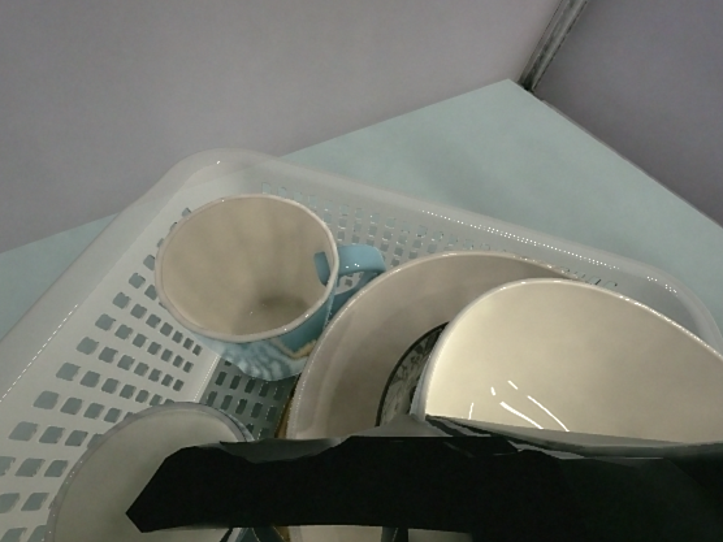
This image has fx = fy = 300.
| the light blue mug at pixel <267, 252> distance from viewpoint | 21 cm. |
| the point at <574, 277> distance from viewpoint | 16 cm. |
| the point at <467, 295> distance from viewpoint | 19 cm. |
